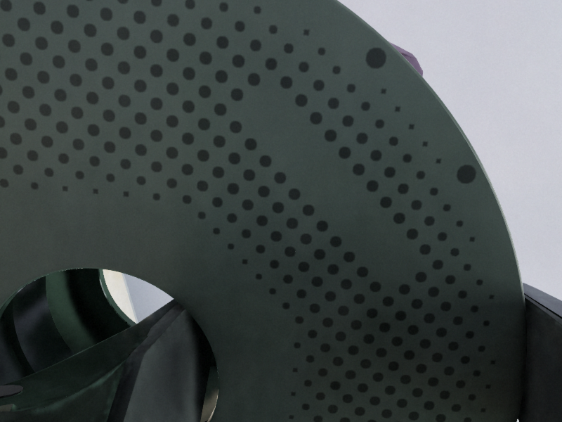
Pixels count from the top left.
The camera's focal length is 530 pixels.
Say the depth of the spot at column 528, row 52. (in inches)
29.1 in

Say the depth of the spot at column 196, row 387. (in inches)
5.2 in

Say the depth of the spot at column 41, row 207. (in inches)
4.7 in

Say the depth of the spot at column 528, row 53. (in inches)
29.1 in

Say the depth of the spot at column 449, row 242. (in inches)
4.4 in

